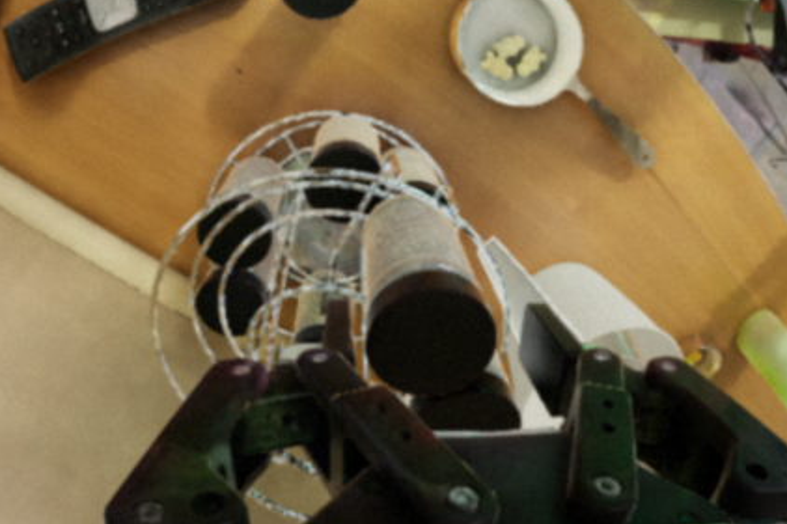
> Homework: in the wrist camera image, how far above or below the gripper axis is the round metal container at <510, 8> in millimeters?
Up: 142 millimetres
> how far left right up down to get on the spot at <653, 170>
Report lengths in millimeters.
Right: 220 millimetres / up: 33 millimetres
> How far is the round metal container at <510, 8> displaced sideways from the gripper fingers in millimeters?
Right: 82 millimetres
> What distance along the pointing axis separates the jaws from the round metal container at <510, 8> in millimeters?
204 millimetres
> How far must the end effector move forward until its tips are level with the spot at <653, 170> in millimeters?
223 millimetres
